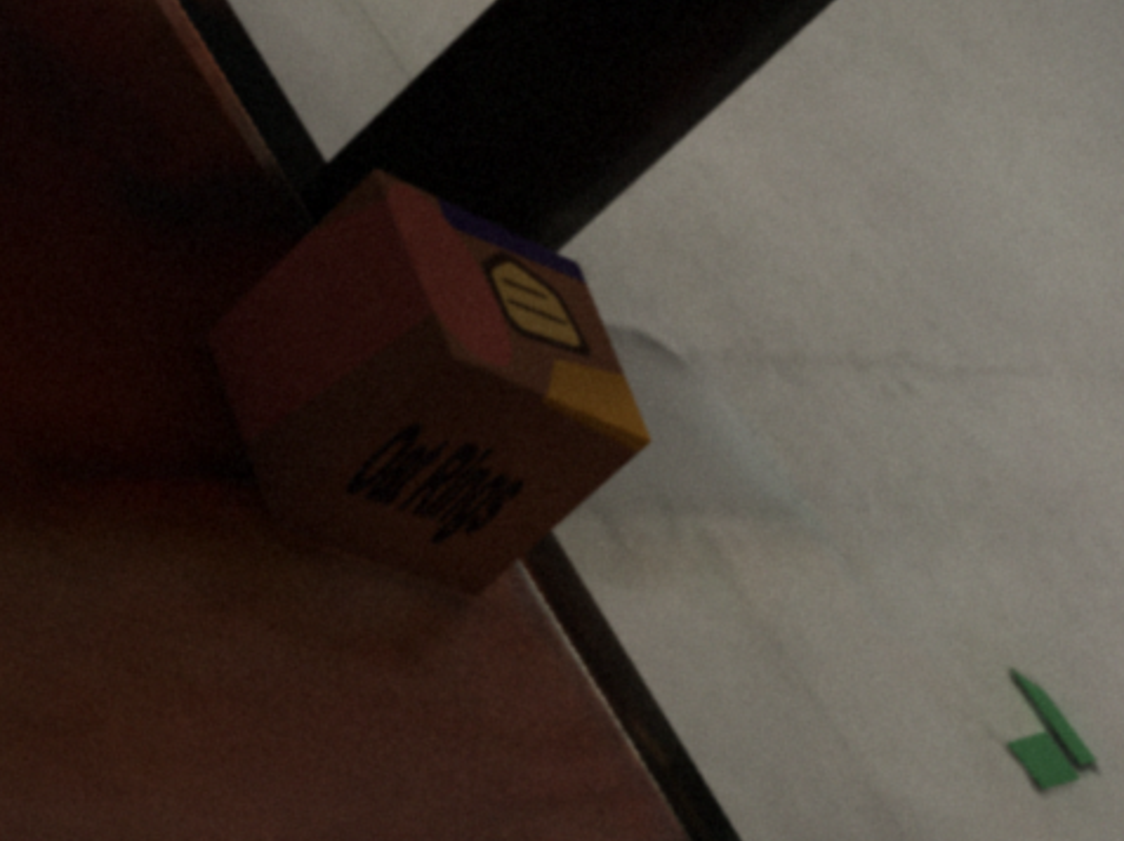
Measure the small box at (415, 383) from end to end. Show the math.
True size ≈ 10.8 cm
Endpoints: (289, 254), (555, 527)
Size in pixels = √((555 - 289)² + (527 - 254)²) = 381 px
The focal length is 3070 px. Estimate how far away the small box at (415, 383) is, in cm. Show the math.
Depth = focal length · true size / size in pixels = 3070 · 10.8 / 381 = 87.0 cm
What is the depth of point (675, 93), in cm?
90.6
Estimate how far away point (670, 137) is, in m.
0.924
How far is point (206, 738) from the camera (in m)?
0.753
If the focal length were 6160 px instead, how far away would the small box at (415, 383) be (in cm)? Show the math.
Depth = focal length · true size / size in pixels = 6160 · 10.8 / 381 = 174.6 cm
